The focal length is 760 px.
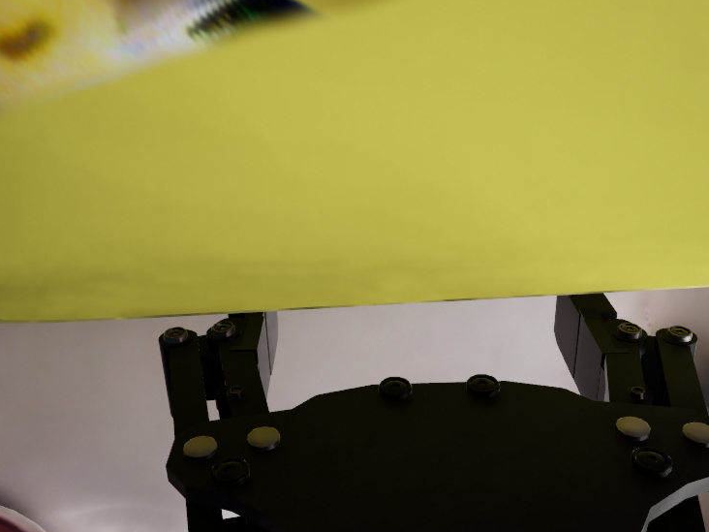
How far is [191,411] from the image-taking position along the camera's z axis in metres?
0.136

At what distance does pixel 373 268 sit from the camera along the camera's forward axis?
0.145 meters

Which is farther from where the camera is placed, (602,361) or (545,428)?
(602,361)

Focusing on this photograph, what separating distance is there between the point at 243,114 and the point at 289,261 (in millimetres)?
28

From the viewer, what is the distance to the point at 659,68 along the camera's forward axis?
0.518ft

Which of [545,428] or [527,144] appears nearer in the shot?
[545,428]

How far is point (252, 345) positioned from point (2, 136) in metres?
0.060

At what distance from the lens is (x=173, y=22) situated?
0.136 meters

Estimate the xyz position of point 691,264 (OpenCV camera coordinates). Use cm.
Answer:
(7.1, 0.0, 16.1)

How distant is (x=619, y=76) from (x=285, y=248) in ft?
0.255

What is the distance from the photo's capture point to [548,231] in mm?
153

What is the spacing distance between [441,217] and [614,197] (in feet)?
0.124

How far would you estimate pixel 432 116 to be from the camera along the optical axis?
147 millimetres

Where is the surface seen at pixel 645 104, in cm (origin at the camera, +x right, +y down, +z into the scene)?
(6.0, -3.4, 15.7)

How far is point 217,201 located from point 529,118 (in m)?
0.064

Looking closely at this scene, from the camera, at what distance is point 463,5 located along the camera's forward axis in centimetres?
14.8

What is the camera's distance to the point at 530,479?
0.114m

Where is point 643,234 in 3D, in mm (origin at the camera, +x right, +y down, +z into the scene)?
(60, -7, 157)

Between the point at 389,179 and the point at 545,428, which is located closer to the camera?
the point at 545,428

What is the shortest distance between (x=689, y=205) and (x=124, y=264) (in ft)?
0.376

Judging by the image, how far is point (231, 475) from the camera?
0.116 metres
